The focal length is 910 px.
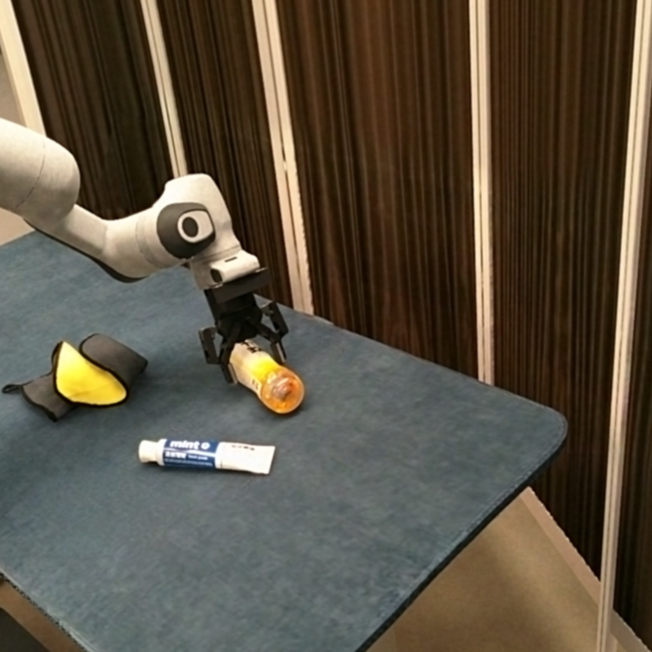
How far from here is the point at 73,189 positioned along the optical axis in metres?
1.22

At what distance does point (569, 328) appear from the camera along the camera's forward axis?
61.55 inches

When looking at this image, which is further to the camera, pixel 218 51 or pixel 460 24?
pixel 218 51

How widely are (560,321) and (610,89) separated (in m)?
0.46

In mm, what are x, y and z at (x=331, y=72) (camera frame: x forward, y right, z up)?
(1855, 12, 518)

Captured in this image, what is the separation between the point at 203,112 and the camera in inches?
88.12

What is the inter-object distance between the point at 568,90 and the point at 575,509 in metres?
0.79

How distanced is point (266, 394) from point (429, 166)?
65.1 centimetres

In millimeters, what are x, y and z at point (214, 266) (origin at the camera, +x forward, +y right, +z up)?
(1412, -173, 92)

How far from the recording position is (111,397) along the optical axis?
1.53 metres

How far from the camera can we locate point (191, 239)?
4.475 feet

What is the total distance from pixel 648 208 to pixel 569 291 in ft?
1.05

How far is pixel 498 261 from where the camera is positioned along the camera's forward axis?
1793 millimetres

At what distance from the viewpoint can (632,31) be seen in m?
1.18

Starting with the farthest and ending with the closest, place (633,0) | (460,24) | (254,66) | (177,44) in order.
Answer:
(177,44) → (254,66) → (460,24) → (633,0)

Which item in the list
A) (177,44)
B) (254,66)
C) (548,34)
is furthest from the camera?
(177,44)

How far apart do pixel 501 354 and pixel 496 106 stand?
0.53 metres

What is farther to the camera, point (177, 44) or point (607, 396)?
point (177, 44)

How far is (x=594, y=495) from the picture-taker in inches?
63.80

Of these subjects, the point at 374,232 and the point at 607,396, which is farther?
the point at 374,232

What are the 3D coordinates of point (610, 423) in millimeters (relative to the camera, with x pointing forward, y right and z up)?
(1500, 465, -160)

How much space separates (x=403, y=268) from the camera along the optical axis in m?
2.00

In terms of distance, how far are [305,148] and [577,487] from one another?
90.8 cm
